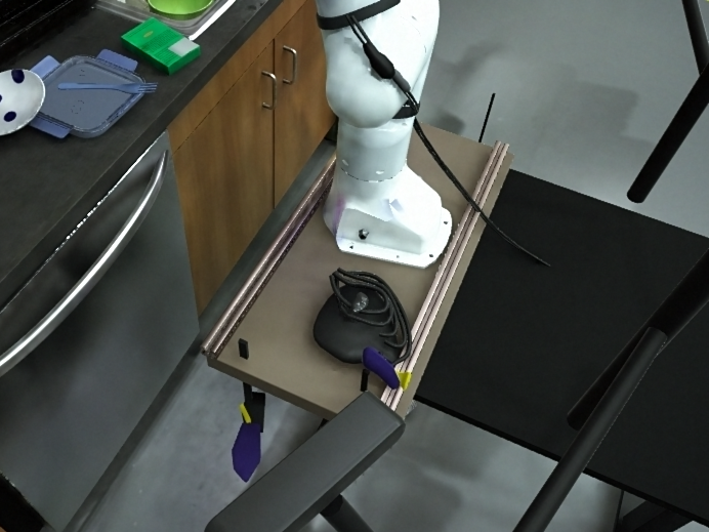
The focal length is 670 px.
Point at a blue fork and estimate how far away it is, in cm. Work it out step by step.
Location: (127, 87)
Opposite edges: (58, 88), (155, 88)
Size in pixels = 155 − 58 = 97 px
True size ≈ 17.6 cm
Distance from the camera = focal length × true size ÷ size in pixels = 670 × 17.6 ÷ 97 = 121.6 cm
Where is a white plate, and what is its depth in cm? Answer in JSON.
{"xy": [5, 114], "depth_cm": 113.7}
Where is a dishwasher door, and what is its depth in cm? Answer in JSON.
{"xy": [56, 414], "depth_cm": 124.8}
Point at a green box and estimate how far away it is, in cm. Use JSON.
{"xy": [157, 53], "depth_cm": 124.1}
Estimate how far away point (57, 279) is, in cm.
108.0
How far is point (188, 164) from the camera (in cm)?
141.1
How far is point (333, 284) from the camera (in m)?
1.007
